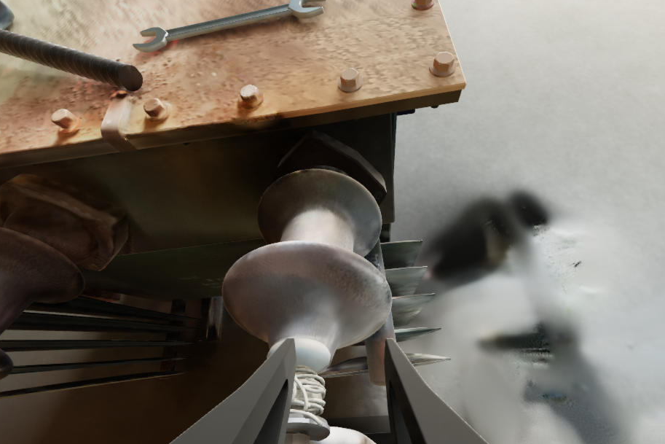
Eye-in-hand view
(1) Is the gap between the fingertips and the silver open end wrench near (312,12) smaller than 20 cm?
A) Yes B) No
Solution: B) No
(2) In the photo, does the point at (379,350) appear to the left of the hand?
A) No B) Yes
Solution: A) No
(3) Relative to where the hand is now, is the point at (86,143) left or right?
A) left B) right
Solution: A) left
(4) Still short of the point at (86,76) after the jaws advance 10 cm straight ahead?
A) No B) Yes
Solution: B) Yes
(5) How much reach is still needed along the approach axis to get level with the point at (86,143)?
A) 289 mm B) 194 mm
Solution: B) 194 mm
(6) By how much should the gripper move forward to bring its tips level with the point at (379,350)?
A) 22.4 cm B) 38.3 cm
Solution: A) 22.4 cm
